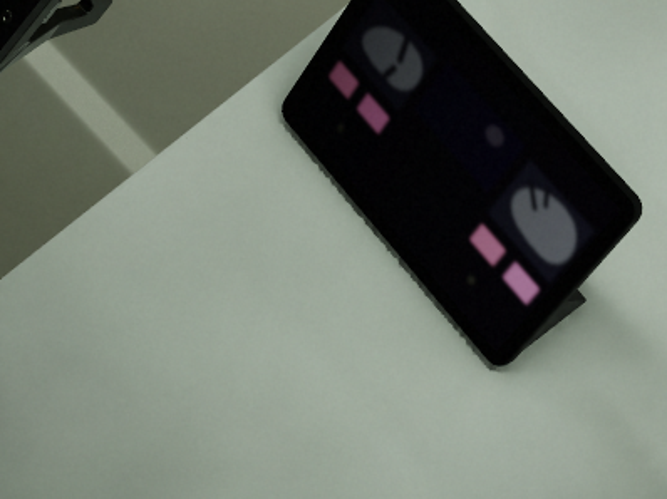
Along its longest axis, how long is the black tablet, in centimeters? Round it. 23 centimetres
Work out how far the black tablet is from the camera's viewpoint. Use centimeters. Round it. 91 centimetres
